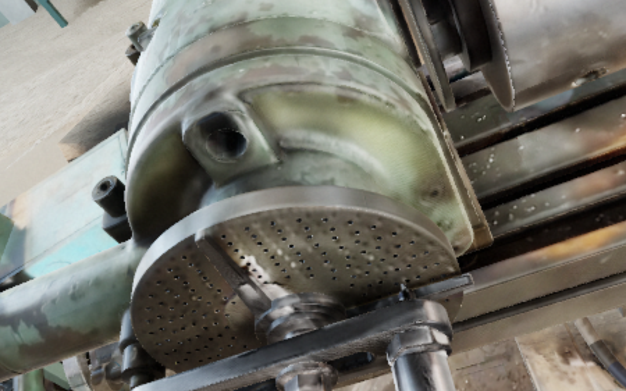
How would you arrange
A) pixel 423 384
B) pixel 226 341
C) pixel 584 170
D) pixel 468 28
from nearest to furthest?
pixel 423 384, pixel 226 341, pixel 468 28, pixel 584 170

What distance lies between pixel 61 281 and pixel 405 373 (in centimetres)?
20.3

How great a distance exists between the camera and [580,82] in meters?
0.33

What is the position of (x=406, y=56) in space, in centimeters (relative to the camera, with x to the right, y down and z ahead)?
(4.9, -7.3, 30.0)

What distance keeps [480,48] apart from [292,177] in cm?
14.2

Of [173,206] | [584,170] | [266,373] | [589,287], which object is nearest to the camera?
[266,373]

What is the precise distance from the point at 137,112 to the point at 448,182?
0.17 m

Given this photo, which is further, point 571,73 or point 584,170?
point 584,170

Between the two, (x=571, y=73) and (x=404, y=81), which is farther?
(x=571, y=73)

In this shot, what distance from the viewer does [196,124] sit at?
24.4cm

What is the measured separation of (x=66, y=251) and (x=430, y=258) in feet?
5.91

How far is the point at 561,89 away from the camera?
325 mm

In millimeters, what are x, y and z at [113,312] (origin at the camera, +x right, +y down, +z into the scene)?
(-107, 63, 300)

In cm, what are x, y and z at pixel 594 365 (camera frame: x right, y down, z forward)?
(57.3, 34.6, 117.5)

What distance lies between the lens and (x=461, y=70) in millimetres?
509

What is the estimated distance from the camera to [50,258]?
181.3 cm

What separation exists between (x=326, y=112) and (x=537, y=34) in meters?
0.11

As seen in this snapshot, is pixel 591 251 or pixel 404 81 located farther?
pixel 591 251

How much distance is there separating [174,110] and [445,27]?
16.3 cm

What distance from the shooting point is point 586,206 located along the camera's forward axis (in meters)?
0.37

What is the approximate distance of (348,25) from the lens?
0.939 feet

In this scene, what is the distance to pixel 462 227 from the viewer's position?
324mm

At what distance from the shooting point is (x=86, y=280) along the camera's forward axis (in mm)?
304
